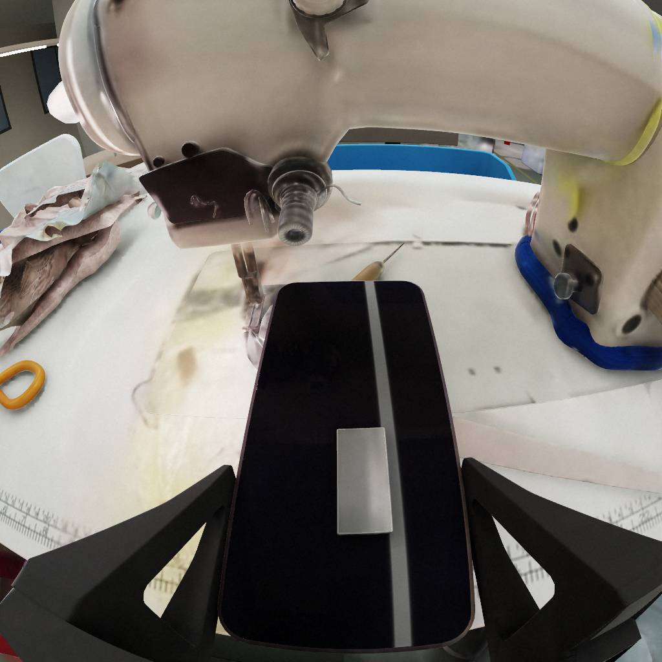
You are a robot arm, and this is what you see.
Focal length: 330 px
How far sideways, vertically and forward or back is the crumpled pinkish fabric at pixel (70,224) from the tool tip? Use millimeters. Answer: left: 277 millimetres / up: 102 millimetres / forward: 180 millimetres
